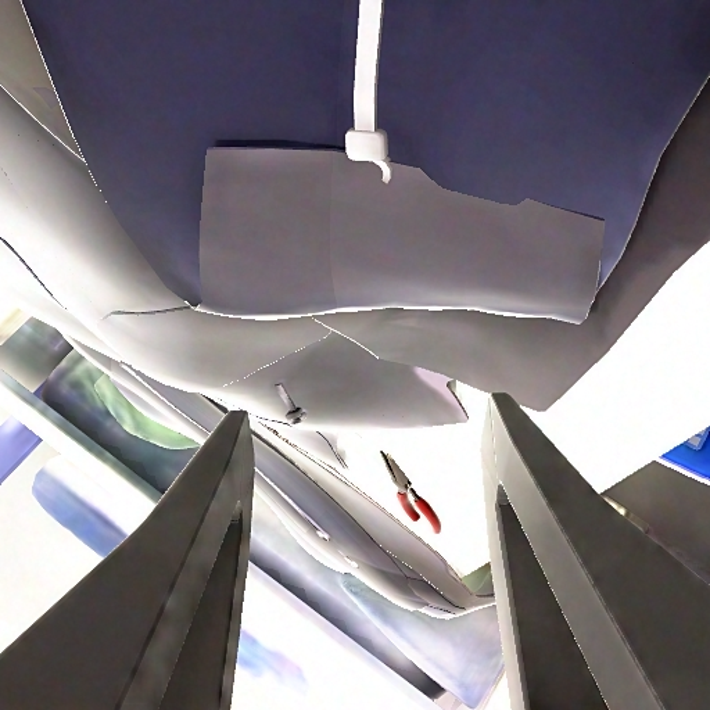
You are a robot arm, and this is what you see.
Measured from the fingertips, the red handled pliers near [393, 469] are 41.4 cm away.
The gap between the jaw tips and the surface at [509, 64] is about 9.0 cm.
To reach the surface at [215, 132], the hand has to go left.
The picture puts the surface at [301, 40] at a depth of 15.7 cm.
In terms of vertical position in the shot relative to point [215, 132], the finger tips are further down.
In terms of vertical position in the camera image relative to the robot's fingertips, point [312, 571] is further down.
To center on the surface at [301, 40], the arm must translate left.
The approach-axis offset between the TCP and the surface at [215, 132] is 9.1 cm.
